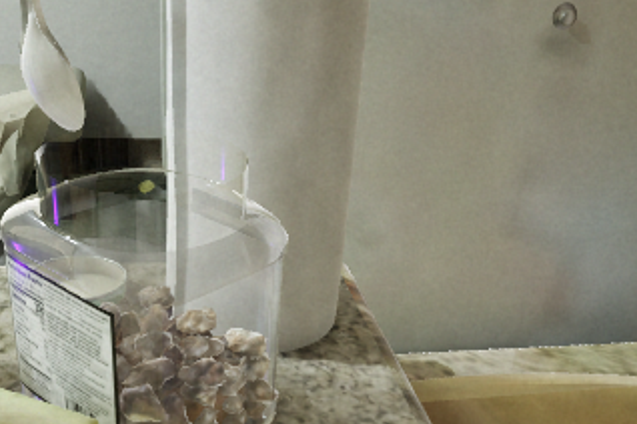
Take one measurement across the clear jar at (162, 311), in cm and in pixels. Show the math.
True size ≈ 14.5 cm
Edge pixels: (12, 311), (279, 311)
Apparent size = 279 - 12 = 267 px
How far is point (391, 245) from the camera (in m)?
2.084
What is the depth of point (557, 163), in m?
2.064
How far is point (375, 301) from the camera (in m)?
2.159
